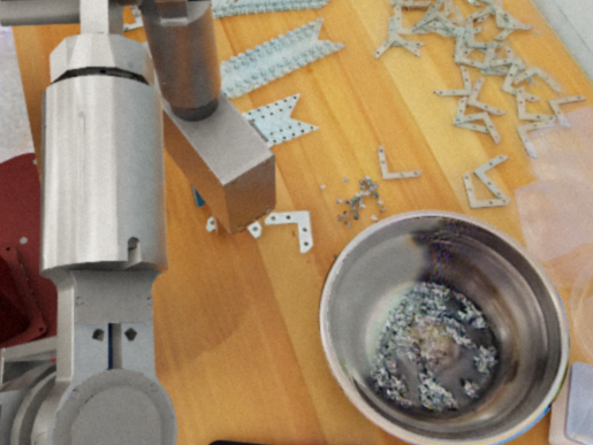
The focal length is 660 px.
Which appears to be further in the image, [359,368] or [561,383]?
[359,368]

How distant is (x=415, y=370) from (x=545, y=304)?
0.123 metres

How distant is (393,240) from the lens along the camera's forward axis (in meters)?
0.581

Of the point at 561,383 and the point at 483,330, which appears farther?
the point at 483,330

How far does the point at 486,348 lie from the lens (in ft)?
1.924

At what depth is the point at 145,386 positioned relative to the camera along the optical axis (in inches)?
12.09

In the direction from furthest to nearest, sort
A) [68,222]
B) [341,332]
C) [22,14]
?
[341,332], [22,14], [68,222]

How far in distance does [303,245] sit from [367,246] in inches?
3.16

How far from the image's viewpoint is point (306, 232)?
0.636 meters

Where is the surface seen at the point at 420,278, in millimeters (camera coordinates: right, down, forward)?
(116, 52, 614)

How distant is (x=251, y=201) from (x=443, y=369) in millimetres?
233

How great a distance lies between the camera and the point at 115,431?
29.1 cm

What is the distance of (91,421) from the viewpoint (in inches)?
11.23

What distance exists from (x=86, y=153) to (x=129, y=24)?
509 mm

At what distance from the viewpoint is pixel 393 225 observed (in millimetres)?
569

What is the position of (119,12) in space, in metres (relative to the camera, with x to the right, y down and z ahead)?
(-0.098, -0.116, 0.356)

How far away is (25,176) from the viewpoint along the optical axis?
114.5 centimetres
